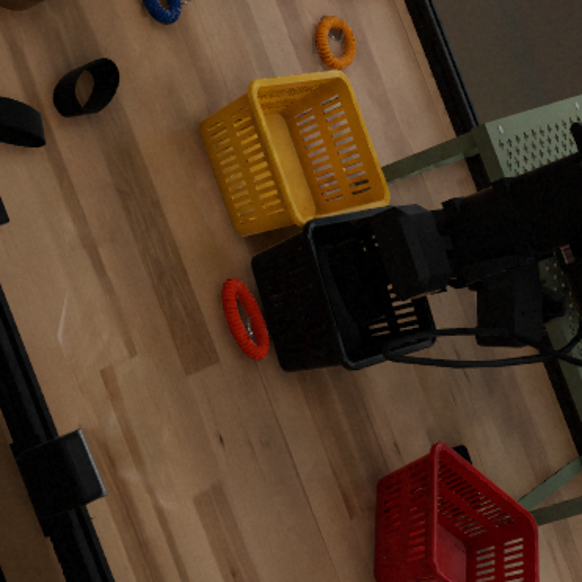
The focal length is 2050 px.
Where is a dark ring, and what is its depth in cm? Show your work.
Location: (109, 77)
Edge pixels: (77, 67), (97, 112)
Span in pixels = √((97 − 77)² + (112 − 67)²) = 49 px
Real span ≈ 3.4 cm
Distance from the camera = focal length × real span ÷ span in pixels = 2050 × 3.4 ÷ 49 = 142.2 cm
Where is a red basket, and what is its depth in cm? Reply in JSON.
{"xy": [411, 556], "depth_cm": 150.0}
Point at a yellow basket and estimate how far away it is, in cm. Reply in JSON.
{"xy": [275, 196], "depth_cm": 148.2}
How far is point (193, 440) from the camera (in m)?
1.385
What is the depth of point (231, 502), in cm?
139.9
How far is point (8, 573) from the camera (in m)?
1.248
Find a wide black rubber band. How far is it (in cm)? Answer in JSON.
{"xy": [3, 112], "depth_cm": 128.7}
